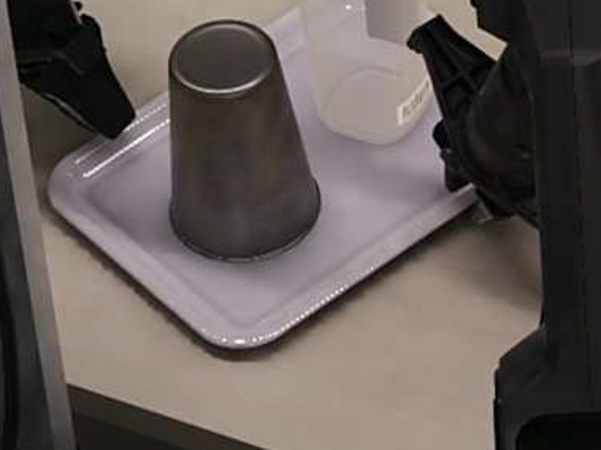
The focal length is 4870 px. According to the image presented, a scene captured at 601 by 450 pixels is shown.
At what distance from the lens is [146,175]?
9.282 ft

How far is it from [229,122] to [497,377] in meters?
0.348

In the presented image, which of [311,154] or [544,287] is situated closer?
[544,287]

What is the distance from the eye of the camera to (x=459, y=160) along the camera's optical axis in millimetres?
2696

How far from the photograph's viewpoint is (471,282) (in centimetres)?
275.1

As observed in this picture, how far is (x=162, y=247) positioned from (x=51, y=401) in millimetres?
291

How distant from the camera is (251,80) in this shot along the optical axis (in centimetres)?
269.8

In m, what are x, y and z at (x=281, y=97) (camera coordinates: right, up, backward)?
(-0.011, 0.071, -2.722)

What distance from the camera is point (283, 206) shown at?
2759mm

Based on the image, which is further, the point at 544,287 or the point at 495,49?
the point at 495,49

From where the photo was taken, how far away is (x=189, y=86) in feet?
8.858

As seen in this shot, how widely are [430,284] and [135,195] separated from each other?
0.188 m

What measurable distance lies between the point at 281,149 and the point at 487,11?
436 millimetres

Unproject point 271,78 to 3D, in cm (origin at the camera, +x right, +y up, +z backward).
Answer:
(-1.6, 8.1, -270.6)

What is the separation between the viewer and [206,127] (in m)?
2.711

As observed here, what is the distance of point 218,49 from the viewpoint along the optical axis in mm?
2718
